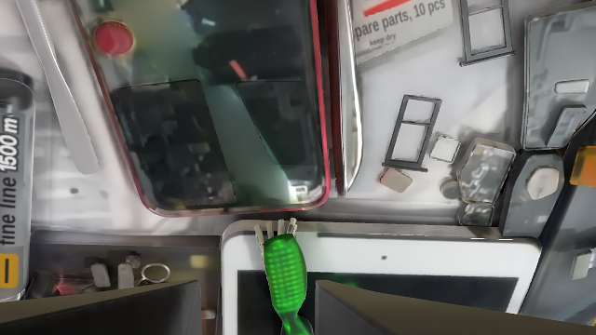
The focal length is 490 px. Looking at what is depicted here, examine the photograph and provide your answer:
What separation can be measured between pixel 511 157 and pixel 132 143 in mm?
147

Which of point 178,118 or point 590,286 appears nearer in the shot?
point 178,118

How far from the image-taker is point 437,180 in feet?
0.68

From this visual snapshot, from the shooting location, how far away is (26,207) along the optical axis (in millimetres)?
190

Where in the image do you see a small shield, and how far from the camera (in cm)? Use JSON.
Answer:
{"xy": [448, 150], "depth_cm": 19.8}

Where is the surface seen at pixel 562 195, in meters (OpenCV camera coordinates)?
(0.105, 0.011, 0.197)

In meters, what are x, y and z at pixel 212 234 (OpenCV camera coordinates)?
(-0.038, 0.030, 0.222)

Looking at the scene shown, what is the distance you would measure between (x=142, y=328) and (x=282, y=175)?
13.1 cm

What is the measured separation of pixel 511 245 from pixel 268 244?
10.4 cm

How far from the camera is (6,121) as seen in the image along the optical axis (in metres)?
0.16

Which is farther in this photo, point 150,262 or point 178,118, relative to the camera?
point 150,262

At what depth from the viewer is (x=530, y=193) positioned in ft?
0.63

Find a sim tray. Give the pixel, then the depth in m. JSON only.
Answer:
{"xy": [506, 21], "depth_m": 0.166}

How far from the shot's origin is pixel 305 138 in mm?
187

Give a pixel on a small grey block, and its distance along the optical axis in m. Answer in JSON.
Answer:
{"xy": [128, 282], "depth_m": 0.212}

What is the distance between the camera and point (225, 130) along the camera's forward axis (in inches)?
7.30

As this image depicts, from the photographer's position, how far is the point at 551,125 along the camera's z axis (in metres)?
0.18

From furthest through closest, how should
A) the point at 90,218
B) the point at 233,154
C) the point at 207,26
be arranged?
the point at 90,218
the point at 233,154
the point at 207,26

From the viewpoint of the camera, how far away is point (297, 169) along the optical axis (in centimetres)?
19.5

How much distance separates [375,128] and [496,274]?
8.8 centimetres
